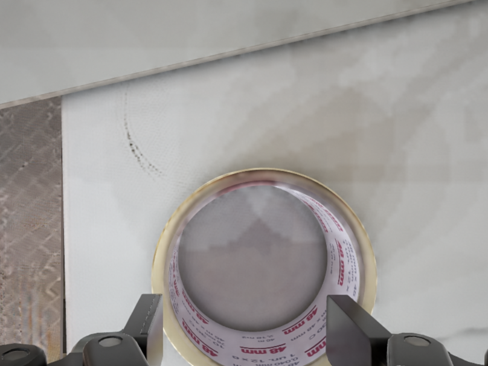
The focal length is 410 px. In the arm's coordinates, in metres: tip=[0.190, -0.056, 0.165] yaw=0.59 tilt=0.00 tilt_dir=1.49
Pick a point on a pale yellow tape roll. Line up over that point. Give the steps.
Pale yellow tape roll: pixel (295, 342)
Where the gripper would land: (230, 266)
Error right in the image ≈ 0.027 m
Error up in the image ≈ -0.029 m
Image right, in the arm's axes = (cos(yaw), sin(yaw)) = (cos(0.59), sin(0.59)) = (0.831, 0.556)
Image up, in the arm's axes = (-sin(yaw), cos(yaw)) = (-0.556, 0.831)
Move = error right × image right + error up × image up = 0.027 × (0.831, 0.556) + (-0.029) × (-0.556, 0.831) = (0.039, -0.009) m
Target = tip + move = (0.190, -0.056) + (0.039, -0.009) = (0.229, -0.065) m
Distance to move = √(0.039² + (-0.009)²) = 0.040 m
Lined up to begin with (within 0.02 m)? 0.040 ≥ 0.02, so no
